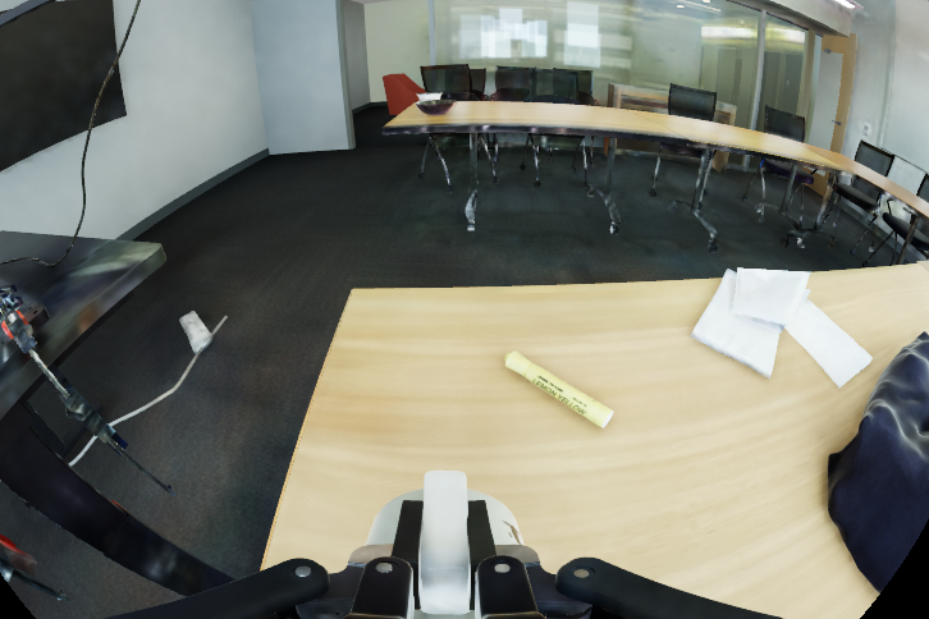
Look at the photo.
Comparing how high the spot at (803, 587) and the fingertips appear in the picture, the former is lower.
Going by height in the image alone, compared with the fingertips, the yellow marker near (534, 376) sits higher.
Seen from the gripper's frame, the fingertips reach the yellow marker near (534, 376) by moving 8.3 centimeters to the right, 1.4 centimeters up and 22.8 centimeters forward.
